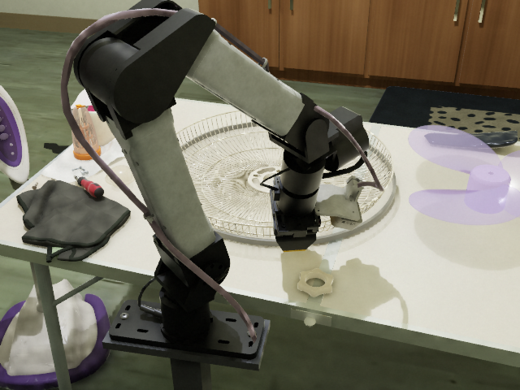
Would the cream nut ring at column 315, row 291 make it through a 0.021 m-wide passage? True or false?

False

distance from the lilac fan blade at column 482, row 205 to the cream nut ring at column 315, row 291? Measure in meters. Roughly is fine.

0.32

